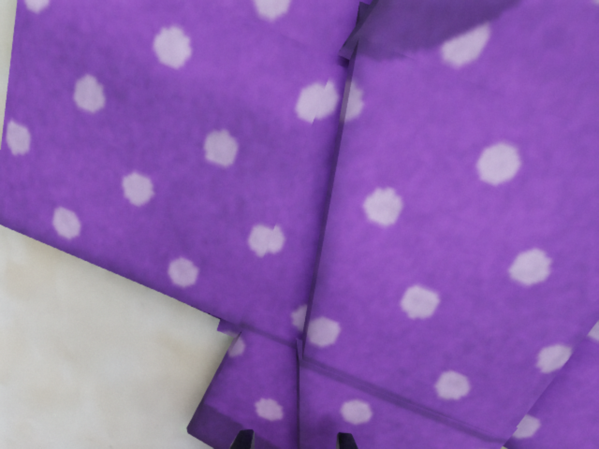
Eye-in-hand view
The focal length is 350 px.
Looking through the wrist camera, the vertical separation between the gripper's forward line and pixel (150, 158) is seven centimetres up.
The side offset from the fingertips to pixel (150, 158) works out to four centimetres left.
You point straight at pixel (401, 344) after moving three centimetres right and two centimetres up.
From the hand's current position, pixel (139, 91) is to the left.
Viewed through the wrist-mounted camera, pixel (139, 91) is displaced vertically from the gripper's boresight by nine centimetres up.
